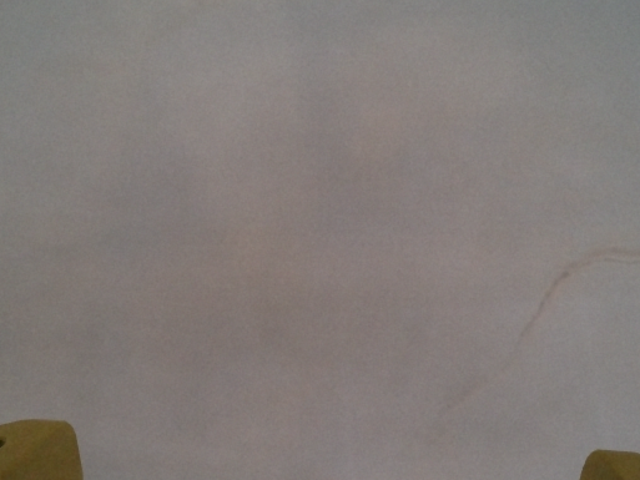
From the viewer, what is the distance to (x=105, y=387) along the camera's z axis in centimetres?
21.0

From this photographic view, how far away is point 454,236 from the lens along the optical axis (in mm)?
221

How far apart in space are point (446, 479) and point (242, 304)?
7.6cm

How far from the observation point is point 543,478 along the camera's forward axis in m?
0.19

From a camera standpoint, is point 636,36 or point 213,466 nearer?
point 213,466

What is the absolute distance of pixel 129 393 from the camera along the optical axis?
209 millimetres

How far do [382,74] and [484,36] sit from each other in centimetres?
3.7

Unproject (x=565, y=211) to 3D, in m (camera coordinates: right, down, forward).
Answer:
(0.075, -0.009, 0.221)

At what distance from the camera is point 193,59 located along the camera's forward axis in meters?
0.25

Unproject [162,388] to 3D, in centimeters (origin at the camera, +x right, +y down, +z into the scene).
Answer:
(-4.5, 4.3, 20.9)

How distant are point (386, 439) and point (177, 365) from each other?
0.208 feet

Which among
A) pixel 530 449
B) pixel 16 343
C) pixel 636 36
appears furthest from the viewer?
pixel 636 36

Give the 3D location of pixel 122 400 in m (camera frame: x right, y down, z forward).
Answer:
(-0.057, 0.046, 0.208)

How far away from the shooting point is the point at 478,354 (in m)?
0.21

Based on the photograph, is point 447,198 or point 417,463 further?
point 447,198

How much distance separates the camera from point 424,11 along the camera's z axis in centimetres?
25.2

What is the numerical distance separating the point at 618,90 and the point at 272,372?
142 millimetres

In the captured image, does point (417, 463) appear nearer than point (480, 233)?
Yes

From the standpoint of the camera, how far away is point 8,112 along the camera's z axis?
0.25m

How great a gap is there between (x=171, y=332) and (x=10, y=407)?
0.05 m

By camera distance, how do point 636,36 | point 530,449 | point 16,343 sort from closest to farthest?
point 530,449 < point 16,343 < point 636,36

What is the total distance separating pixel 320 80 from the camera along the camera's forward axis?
0.802 feet

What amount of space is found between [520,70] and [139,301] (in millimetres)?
143
